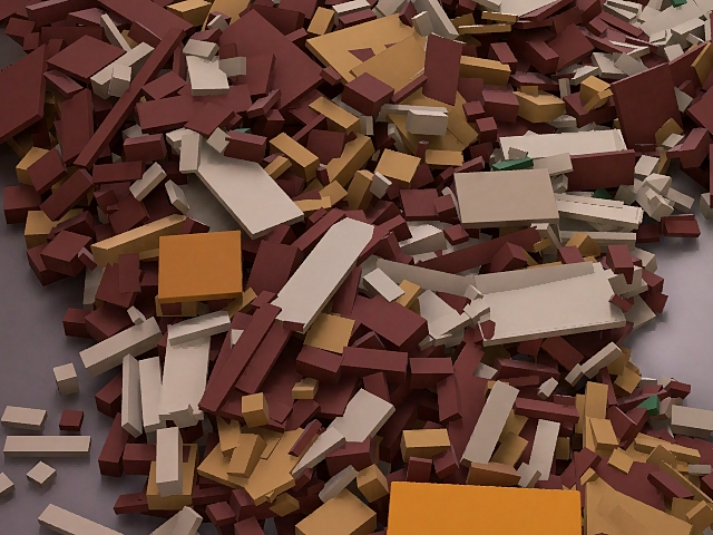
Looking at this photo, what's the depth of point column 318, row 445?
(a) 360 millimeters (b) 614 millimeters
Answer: a
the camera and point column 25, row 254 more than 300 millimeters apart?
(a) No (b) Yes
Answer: b
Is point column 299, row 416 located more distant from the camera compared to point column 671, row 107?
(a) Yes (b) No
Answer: b
